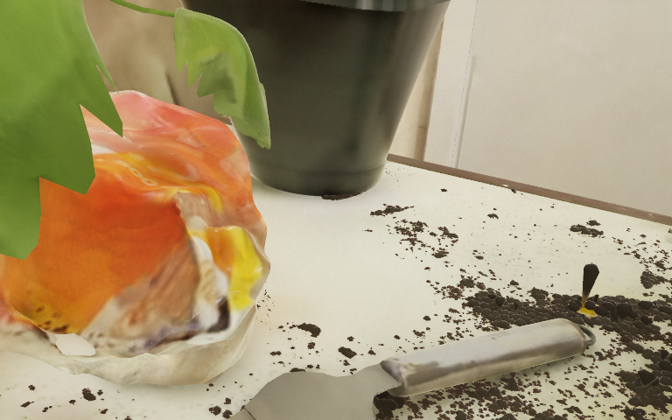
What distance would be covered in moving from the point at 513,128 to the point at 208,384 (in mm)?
963

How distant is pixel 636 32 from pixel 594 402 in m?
0.883

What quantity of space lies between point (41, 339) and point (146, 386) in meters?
0.055

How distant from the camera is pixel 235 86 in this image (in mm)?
176

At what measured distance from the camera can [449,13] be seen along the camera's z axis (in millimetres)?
1161

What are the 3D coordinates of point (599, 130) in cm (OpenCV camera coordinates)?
(40.3, -12.1, 113.1)

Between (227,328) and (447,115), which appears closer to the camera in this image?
(227,328)

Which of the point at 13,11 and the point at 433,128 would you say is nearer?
the point at 13,11

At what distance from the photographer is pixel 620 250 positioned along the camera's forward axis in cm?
46.2

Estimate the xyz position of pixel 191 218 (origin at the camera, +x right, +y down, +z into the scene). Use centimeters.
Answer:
(-5.8, 0.3, 29.6)

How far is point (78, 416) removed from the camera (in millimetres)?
280

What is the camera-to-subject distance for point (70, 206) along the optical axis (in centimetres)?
31.2

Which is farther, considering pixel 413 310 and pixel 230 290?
pixel 413 310

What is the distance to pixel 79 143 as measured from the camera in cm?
14.0

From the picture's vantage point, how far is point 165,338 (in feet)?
1.006

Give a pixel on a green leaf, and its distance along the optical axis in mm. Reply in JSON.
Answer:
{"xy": [225, 45], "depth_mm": 172}

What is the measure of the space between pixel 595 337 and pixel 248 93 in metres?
0.244

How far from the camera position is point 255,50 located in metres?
0.441

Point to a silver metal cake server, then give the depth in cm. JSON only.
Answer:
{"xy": [499, 360], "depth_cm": 30.8}
